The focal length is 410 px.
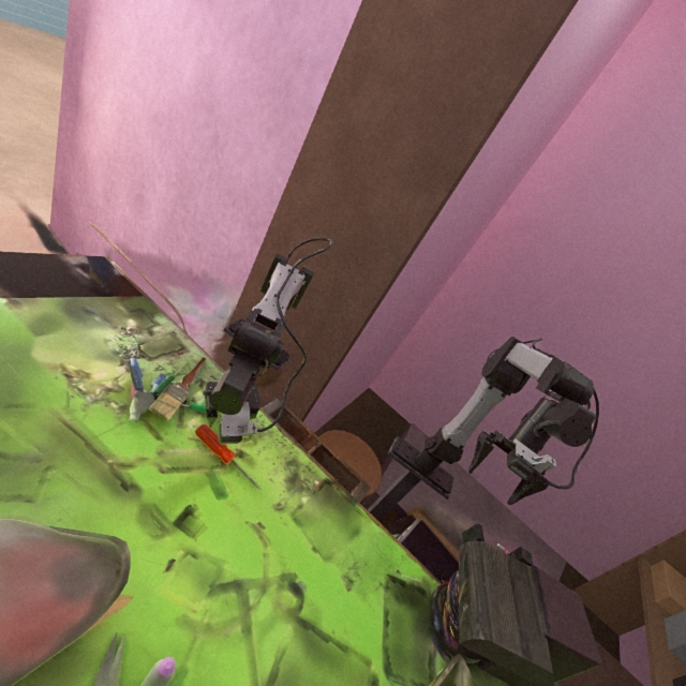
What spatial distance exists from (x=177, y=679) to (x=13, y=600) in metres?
0.27

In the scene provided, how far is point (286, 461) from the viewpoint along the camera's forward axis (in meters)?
1.01

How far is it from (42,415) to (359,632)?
29.62 inches

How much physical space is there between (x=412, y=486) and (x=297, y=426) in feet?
1.28

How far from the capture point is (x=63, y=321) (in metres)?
1.01

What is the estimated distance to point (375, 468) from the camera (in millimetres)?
1639

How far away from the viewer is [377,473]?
1.63m

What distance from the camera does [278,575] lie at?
80.2cm

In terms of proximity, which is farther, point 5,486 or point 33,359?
point 33,359

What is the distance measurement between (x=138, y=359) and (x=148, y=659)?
634 millimetres

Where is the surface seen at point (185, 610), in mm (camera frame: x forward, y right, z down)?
(691, -263, 448)

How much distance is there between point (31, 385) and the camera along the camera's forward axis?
853mm

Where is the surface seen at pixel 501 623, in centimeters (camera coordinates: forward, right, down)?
(73.0, 28.0, 49.6)

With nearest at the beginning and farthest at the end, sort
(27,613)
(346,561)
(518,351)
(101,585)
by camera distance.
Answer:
(27,613) < (101,585) < (346,561) < (518,351)

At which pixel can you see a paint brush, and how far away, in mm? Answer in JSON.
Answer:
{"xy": [167, 411], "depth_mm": 921}

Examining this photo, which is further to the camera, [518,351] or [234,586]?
[518,351]

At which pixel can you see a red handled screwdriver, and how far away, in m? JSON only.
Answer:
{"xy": [222, 451], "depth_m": 0.916}

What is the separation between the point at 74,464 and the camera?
2.552ft

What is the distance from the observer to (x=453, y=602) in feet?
2.76
